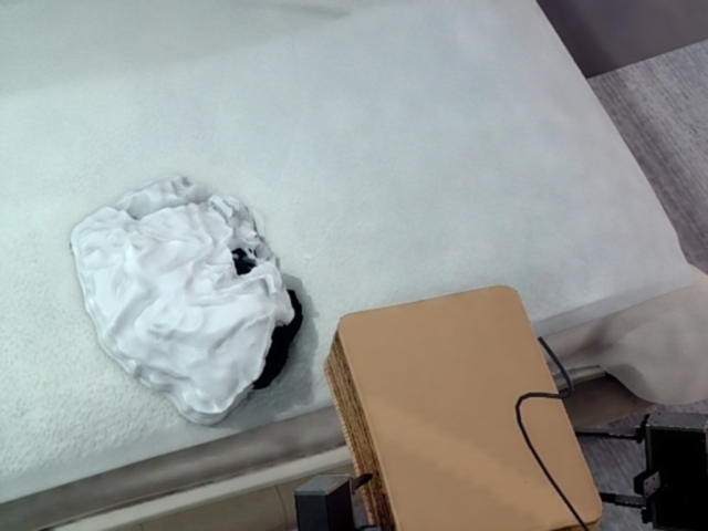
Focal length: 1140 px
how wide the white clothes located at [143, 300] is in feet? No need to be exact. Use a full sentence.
The white clothes located at [143, 300] is roughly 1 foot across.
